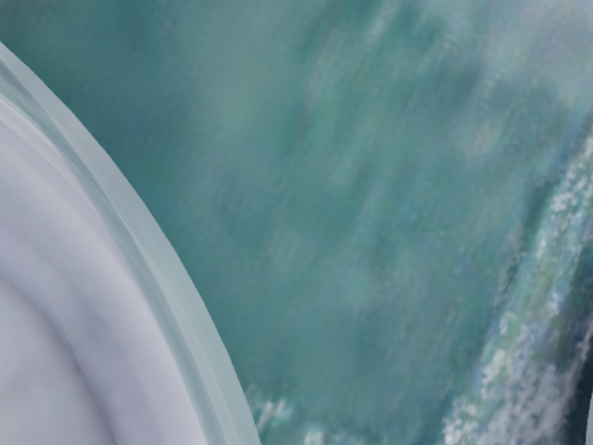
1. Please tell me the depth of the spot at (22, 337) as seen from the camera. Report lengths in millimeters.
260 millimeters
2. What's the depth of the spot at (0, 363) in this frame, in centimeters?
25.9 centimeters
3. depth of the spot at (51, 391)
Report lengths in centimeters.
25.9 centimeters
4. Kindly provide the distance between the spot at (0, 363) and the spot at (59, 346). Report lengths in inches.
0.4 inches
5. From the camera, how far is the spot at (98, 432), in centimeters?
25.9 centimeters
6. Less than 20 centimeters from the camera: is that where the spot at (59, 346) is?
no
